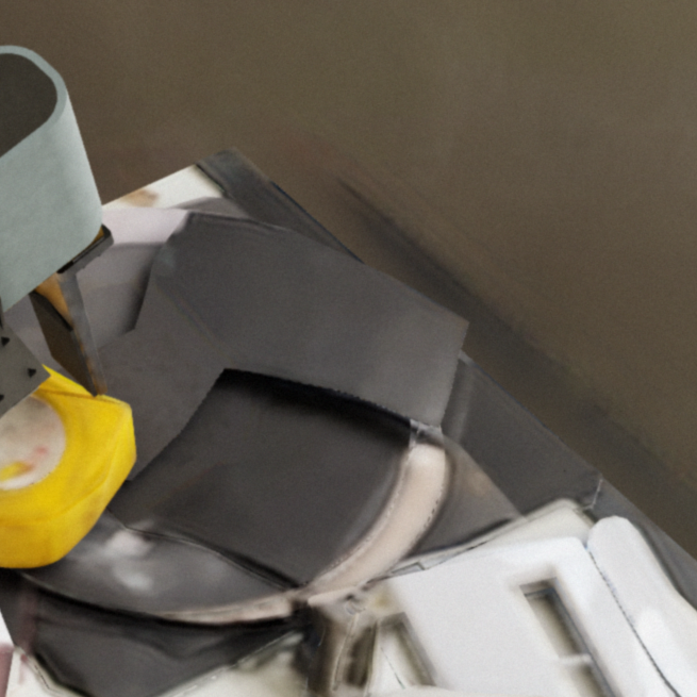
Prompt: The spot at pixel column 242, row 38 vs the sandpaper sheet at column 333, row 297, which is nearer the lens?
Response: sandpaper sheet at column 333, row 297

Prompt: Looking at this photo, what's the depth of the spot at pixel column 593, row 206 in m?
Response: 2.77

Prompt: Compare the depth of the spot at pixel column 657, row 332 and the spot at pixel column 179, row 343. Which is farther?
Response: spot at pixel column 657, row 332

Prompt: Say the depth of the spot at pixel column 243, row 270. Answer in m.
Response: 2.14

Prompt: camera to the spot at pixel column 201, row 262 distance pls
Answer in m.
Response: 2.14

